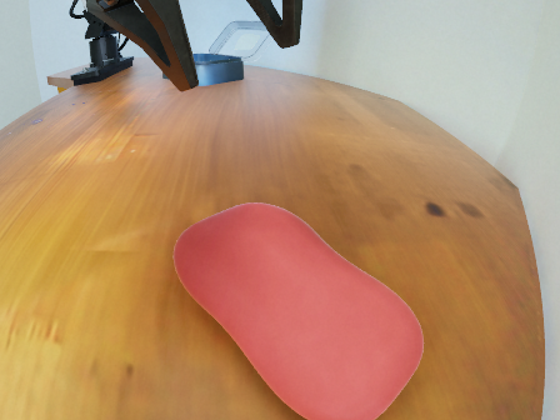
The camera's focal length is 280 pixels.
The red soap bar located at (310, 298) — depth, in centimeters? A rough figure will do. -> 7
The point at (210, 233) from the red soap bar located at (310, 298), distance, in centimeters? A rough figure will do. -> 4
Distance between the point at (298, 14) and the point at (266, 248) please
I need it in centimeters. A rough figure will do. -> 13
